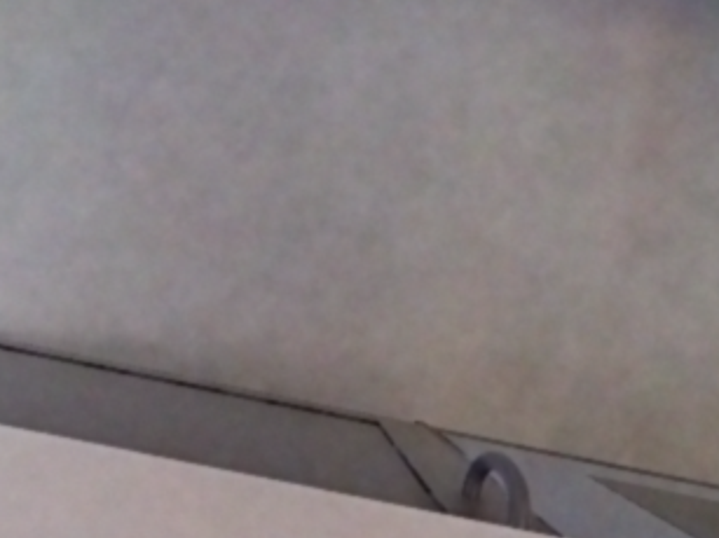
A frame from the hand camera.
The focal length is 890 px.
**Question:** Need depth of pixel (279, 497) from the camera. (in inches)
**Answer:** about 8.2 in

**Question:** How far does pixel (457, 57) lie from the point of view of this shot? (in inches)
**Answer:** about 26.7 in

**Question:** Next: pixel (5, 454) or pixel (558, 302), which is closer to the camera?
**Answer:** pixel (5, 454)

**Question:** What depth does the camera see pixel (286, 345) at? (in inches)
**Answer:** about 26.0 in

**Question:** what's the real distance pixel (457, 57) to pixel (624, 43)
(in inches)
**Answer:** about 4.8 in

